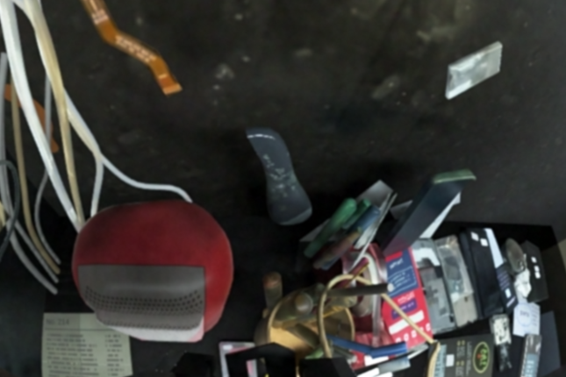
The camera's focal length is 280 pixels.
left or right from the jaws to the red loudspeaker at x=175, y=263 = Left
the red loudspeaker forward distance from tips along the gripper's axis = 92 millimeters
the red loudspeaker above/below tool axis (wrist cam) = Up 25 millimeters
